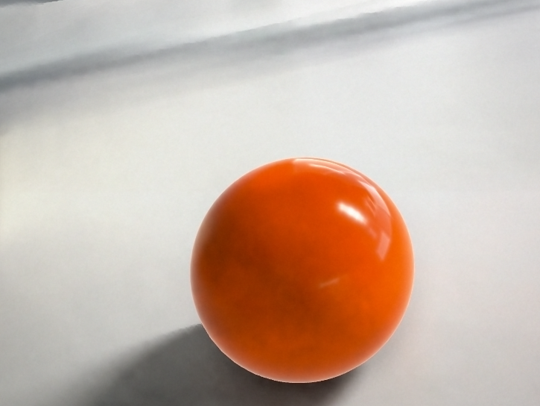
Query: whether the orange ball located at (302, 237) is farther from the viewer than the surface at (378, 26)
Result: No.
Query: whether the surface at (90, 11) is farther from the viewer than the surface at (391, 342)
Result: Yes.
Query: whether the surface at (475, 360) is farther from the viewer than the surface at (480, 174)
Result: No.
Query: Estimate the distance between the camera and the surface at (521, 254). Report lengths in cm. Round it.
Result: Approx. 19 cm.
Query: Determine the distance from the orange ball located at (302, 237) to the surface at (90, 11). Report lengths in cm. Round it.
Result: Approx. 48 cm.
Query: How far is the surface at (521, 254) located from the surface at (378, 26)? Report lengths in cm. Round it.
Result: Approx. 22 cm.
